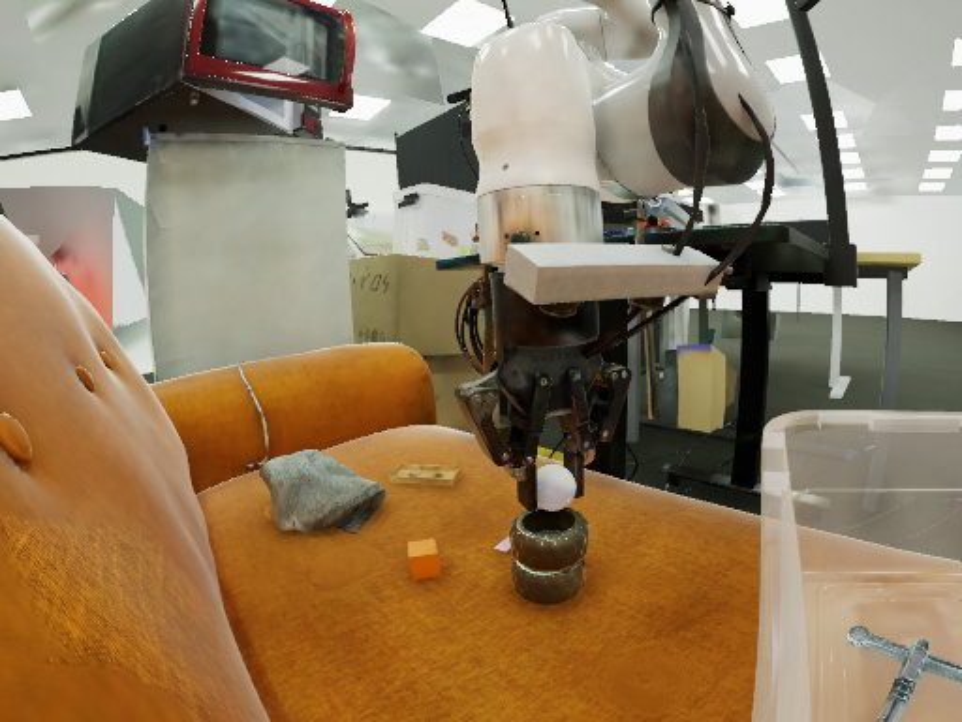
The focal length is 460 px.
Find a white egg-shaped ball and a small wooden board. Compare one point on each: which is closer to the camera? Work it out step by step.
White egg-shaped ball: pixel (560, 489), depth ≈ 32.6 cm
Small wooden board: pixel (399, 474), depth ≈ 59.6 cm
Compare the depths: 32.6 < 59.6
Answer: white egg-shaped ball
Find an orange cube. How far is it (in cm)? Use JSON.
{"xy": [425, 565], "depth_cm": 36.9}
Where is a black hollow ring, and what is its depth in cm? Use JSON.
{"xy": [545, 529], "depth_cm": 36.2}
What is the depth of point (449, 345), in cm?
166.7
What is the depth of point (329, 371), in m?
0.800
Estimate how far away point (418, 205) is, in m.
1.612
